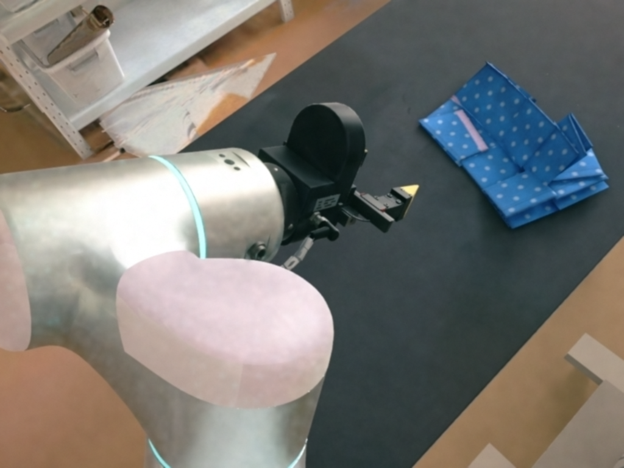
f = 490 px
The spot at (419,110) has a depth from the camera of 93.5 centimetres.
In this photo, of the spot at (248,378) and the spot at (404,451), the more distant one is the spot at (404,451).
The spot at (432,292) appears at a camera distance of 73.9 centimetres.
